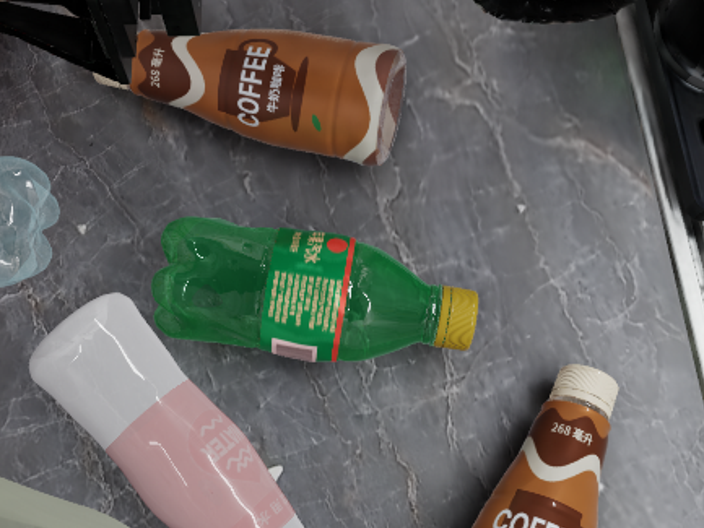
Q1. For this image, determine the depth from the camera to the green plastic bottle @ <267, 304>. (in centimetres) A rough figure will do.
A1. 50

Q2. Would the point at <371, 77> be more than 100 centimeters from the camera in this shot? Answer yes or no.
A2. no

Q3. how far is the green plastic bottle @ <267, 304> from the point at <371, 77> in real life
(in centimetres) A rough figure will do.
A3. 12

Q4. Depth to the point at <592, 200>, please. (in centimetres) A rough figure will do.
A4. 59

